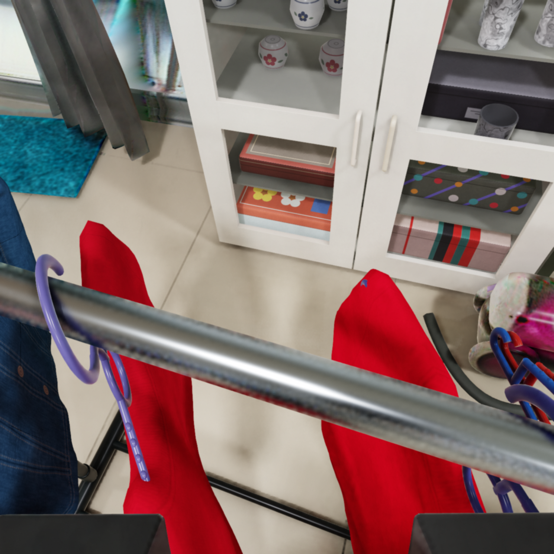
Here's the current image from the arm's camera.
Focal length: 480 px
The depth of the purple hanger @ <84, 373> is 210 mm.
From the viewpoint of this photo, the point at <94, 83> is 1396 mm away.
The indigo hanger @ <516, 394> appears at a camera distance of 187 mm.
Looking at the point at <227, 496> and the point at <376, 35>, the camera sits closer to the point at <376, 35>.
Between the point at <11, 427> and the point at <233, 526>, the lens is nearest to the point at <11, 427>.
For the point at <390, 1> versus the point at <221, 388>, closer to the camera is the point at <390, 1>.
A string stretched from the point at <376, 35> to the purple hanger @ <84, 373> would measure 757 mm.
